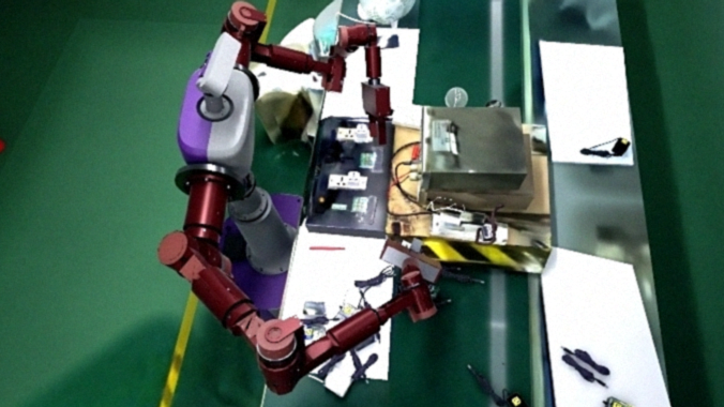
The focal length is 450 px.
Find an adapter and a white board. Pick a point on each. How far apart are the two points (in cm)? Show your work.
Adapter: pixel (521, 405), depth: about 121.9 cm
White board: pixel (613, 313), depth: about 133.2 cm
Offset across the image: about 38.7 cm
Depth offset = 133.2 - 121.9 = 11.3 cm
Straight-line distance = sqrt(offset across the image^2 + depth offset^2) = sqrt(38.7^2 + 11.3^2) = 40.3 cm
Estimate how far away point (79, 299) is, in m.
2.28
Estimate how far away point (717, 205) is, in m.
2.32
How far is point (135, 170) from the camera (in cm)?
258.3
